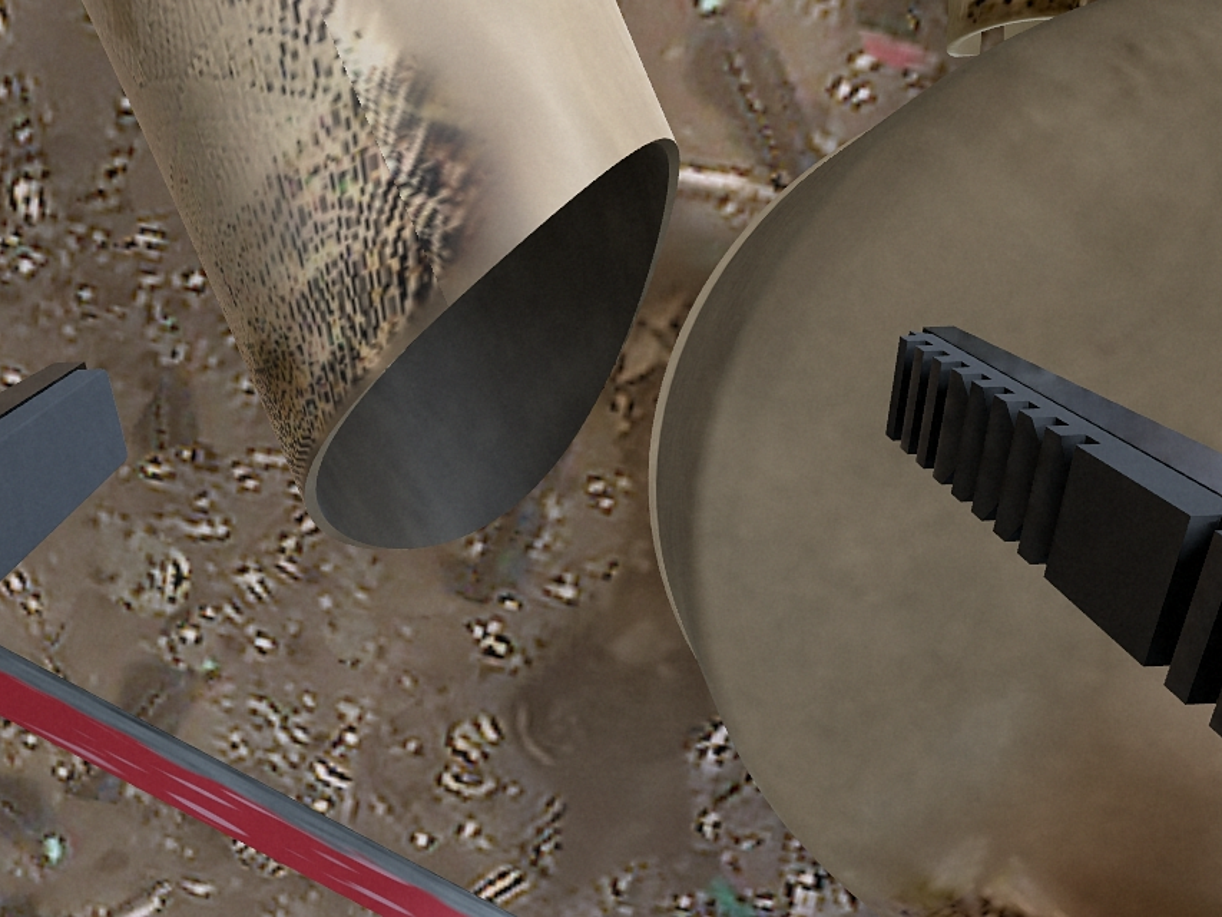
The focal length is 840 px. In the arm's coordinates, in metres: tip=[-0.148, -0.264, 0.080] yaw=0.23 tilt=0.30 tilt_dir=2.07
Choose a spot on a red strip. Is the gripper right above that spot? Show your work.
Red strip: at (53, 718)
Going straight down, the gripper lands at: (547, 373)
Gap right in the image ~ -0.141 m
Gap up in the image ~ -0.089 m
Image right, in the arm's axes = (cos(yaw), sin(yaw)) = (cos(0.23), sin(0.23)) = (0.974, 0.228)
Image up, in the arm's axes = (-sin(yaw), cos(yaw)) = (-0.228, 0.974)
Move = gap right * image right + gap up * image up = -0.141 * (0.974, 0.228) + (-0.089) * (-0.228, 0.974) = (-0.117, -0.119) m
Goal = tip + move = (-0.148, -0.264) + (-0.117, -0.119) = (-0.265, -0.383) m
Distance to move = sqrt((-0.117)**2 + (-0.119)**2) = 0.167 m
Lined up (within 0.02 m)? 0.167 >= 0.02, so no
